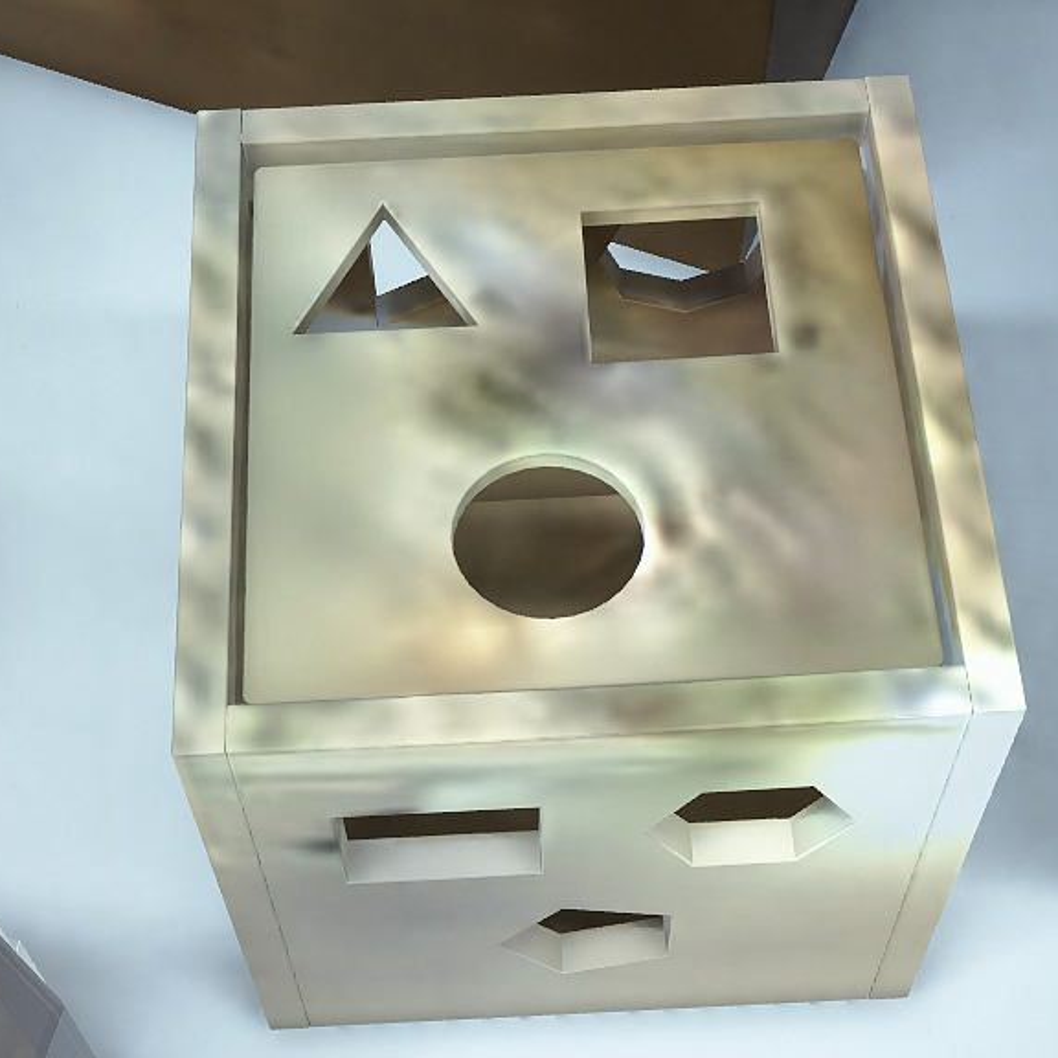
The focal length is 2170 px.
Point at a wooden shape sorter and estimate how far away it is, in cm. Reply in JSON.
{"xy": [774, 447], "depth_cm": 39.2}
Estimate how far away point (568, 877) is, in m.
0.411
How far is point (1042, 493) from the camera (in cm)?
54.8
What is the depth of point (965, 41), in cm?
62.7
